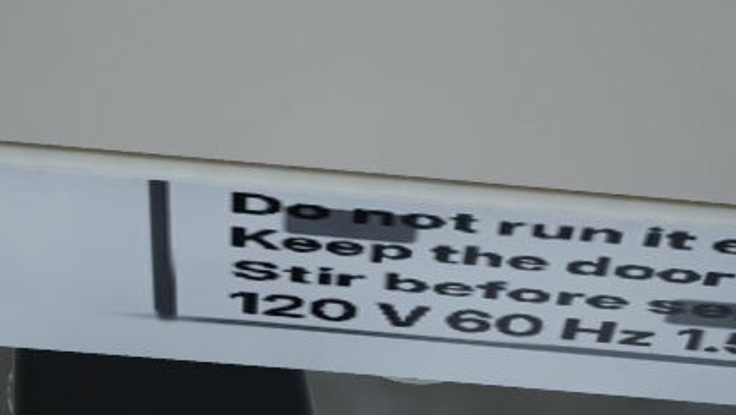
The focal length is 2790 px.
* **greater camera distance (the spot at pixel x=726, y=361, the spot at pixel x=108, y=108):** spot at pixel x=726, y=361
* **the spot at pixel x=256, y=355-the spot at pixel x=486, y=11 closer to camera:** spot at pixel x=486, y=11
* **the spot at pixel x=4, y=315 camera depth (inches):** 7.5
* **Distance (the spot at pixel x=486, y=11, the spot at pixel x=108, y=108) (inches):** 0.9
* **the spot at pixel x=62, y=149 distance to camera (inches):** 6.3
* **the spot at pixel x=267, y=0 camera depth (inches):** 6.5
